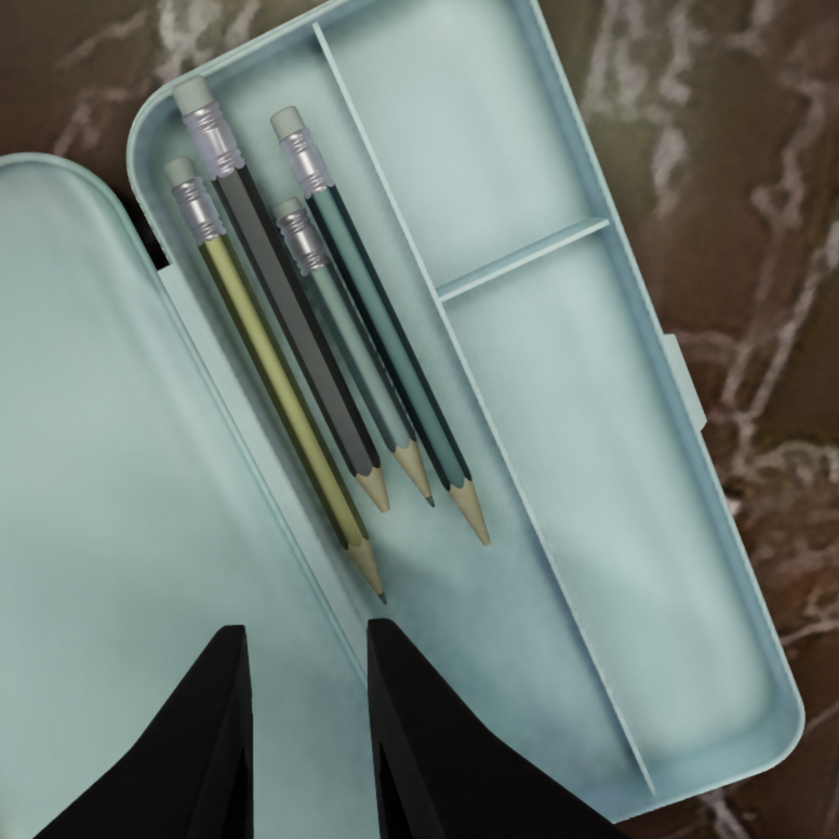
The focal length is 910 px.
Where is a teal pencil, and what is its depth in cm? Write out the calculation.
Location: (331, 298)
Opposite edges: (283, 201), (434, 506)
Size in pixels = √((434 − 283)² + (506 − 201)²) = 340 px
Physical size ≈ 7.9 cm
Depth = focal length × physical size ÷ size in pixels = 910 × 7.9 ÷ 340 = 21.1 cm
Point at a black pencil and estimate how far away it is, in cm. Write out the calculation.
Location: (353, 448)
Opposite edges: (185, 80), (388, 511)
Size in pixels = √((388 − 185)² + (511 − 80)²) = 476 px
Physical size ≈ 10.5 cm
Depth = focal length × physical size ÷ size in pixels = 910 × 10.5 ÷ 476 = 20.1 cm
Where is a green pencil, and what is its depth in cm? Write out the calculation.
Location: (371, 298)
Opposite edges: (281, 109), (486, 545)
Size in pixels = √((486 − 281)² + (545 − 109)²) = 482 px
Physical size ≈ 11.0 cm
Depth = focal length × physical size ÷ size in pixels = 910 × 11.0 ÷ 482 = 20.8 cm
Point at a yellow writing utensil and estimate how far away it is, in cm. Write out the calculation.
Location: (284, 394)
Opposite edges: (174, 159), (384, 604)
Size in pixels = √((384 − 174)² + (604 − 159)²) = 492 px
Physical size ≈ 11.5 cm
Depth = focal length × physical size ÷ size in pixels = 910 × 11.5 ÷ 492 = 21.3 cm
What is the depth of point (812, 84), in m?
0.193
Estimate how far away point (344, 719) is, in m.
0.219
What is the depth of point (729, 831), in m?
0.248
